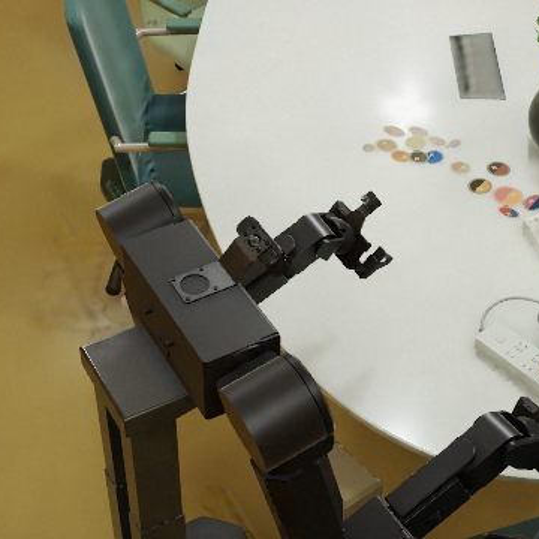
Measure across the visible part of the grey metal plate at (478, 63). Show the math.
True span ≈ 11.8 cm
Edge pixels: (455, 72), (498, 64)
Apparent span = √((498 - 455)² + (72 - 64)²) = 44 px
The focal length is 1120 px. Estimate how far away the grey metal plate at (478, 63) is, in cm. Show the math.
Depth = focal length · true span / apparent span = 1120 · 11.8 / 44 = 300.4 cm
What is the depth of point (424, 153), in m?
2.601
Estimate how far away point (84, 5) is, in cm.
277.8
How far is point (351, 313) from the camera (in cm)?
224.2
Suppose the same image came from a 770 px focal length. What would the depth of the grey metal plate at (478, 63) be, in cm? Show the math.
Depth = focal length · true span / apparent span = 770 · 11.8 / 44 = 206.5 cm
